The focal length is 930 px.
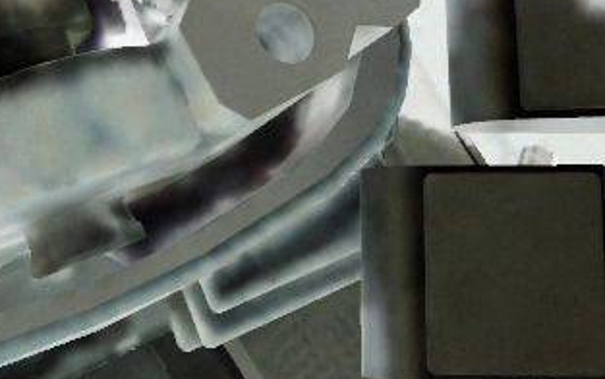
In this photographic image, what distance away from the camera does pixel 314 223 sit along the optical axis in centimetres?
15.1

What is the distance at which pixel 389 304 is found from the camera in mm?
126

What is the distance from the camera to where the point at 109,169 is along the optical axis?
0.341 ft

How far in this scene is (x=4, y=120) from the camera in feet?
0.330

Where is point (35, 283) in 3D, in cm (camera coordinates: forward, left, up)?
(18.2, 5.2, -1.8)

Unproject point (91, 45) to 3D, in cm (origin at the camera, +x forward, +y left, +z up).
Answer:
(15.1, 3.4, 2.4)

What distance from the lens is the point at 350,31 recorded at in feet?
0.390

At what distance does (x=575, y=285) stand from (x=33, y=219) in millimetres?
70

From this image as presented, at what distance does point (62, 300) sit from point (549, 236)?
6.4cm

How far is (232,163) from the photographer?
158mm

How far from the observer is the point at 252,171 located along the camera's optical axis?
15.9 centimetres

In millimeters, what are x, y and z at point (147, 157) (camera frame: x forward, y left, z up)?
(107, 18, 4)

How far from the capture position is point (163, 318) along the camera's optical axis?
192mm

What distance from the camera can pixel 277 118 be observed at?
0.535 feet
